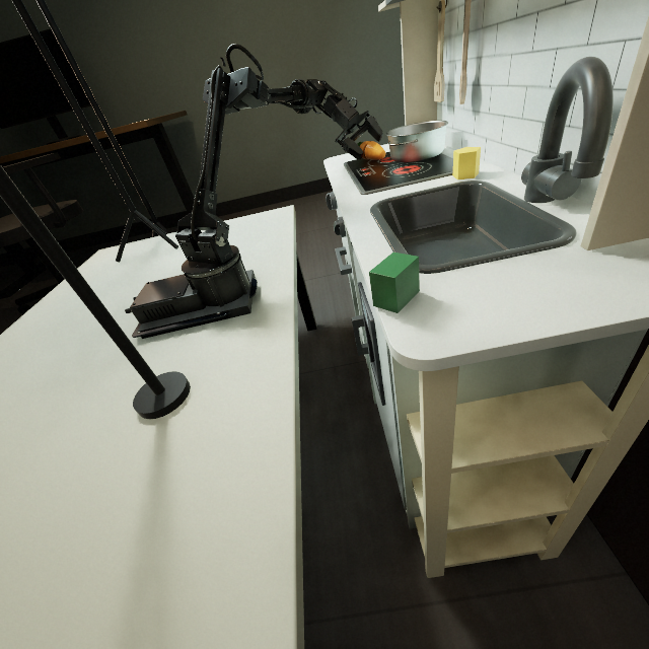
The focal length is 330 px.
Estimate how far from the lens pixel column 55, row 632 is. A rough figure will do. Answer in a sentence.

The depth is 25 cm.

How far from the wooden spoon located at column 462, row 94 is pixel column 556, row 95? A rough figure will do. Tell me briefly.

Around 28 cm, point to point.

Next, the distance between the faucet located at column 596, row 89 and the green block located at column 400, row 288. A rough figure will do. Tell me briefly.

Straight line: 23 cm.

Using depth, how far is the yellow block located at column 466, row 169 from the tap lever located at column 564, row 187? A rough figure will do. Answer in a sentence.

I'd say 18 cm.

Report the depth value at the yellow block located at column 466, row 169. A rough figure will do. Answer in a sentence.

The camera is 51 cm from the yellow block located at column 466, row 169.

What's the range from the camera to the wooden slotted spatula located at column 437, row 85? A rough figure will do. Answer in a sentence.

It's about 66 cm away.

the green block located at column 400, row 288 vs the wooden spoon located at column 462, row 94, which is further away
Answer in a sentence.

The wooden spoon is farther.

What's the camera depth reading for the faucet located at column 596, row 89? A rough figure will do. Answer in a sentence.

That's 26 cm.

